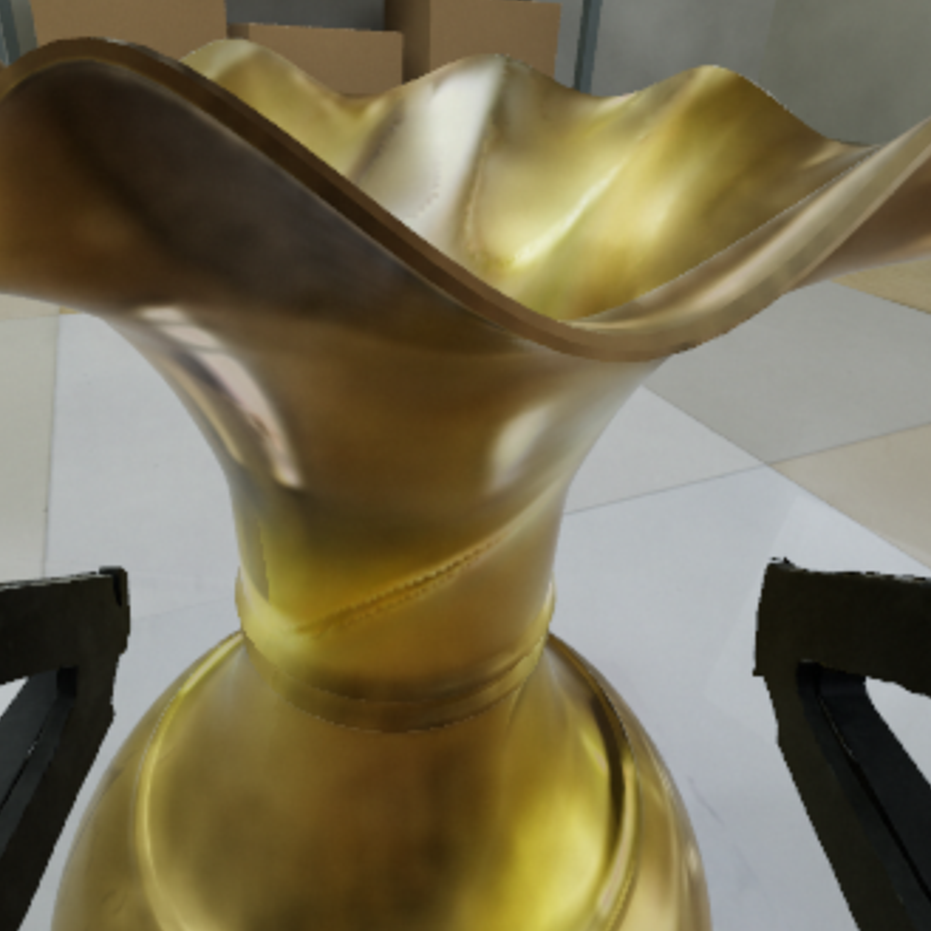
**How far forward of the tool tip is point (587, 188), along the tool axis? Answer in m. Number only.**
0.028

**gripper cam: up or down to line up with point (706, 114)?**
up

**Within 0.05 m, is the end effector aimed at point (587, 188)?**
No

**What is the depth gap between the gripper fingertips and point (706, 114), along the approach direction only? Answer in m. Number only.**
0.022

**Point (742, 921): how far in front of the fingers, along the direction the hand points? Answer in m. Number only.**
0.166

**What horizontal-and-vertical displacement aligns the gripper with point (742, 921)? Answer in m.**
right: 0.132 / down: 0.239

